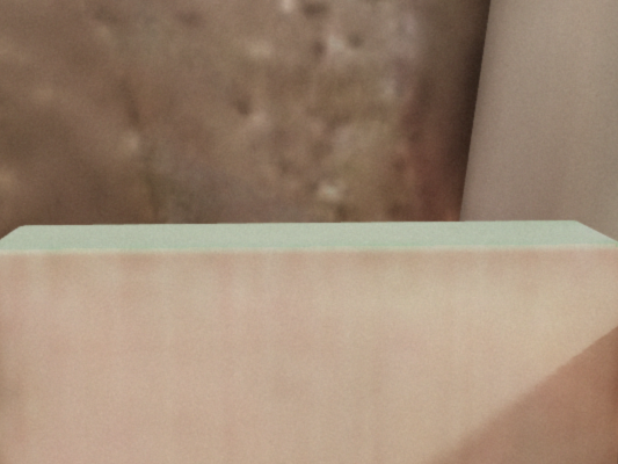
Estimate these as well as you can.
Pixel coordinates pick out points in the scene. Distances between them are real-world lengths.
Input: What distance separates the spot at pixel (357, 248) from the spot at pixel (413, 429)? Tell me briefly.
Output: They're about 0.021m apart.
Input: Check whether the distance from the camera to the spot at pixel (357, 248) is below 0.07m.
Output: No
Input: In three-dimensional space, how far apart are the spot at pixel (543, 383) and the spot at pixel (147, 336)? Tell me briefly.
Output: Close to 0.043m.
Input: What's the distance to the spot at pixel (413, 429) from the camera position? Tell me briefly.
Output: Somewhere near 0.114m.
Input: Need to know the nearer one: the spot at pixel (499, 41) or the spot at pixel (58, 263). Tell me briefly.
Output: The closer one is the spot at pixel (58, 263).
Input: What depth does the camera see the spot at pixel (334, 463) at? Tell me briefly.
Output: Estimated at 0.114m.
Input: If I'm looking through this camera, how far away is the spot at pixel (147, 336)? Tell me briefly.
Output: Close to 0.111m.
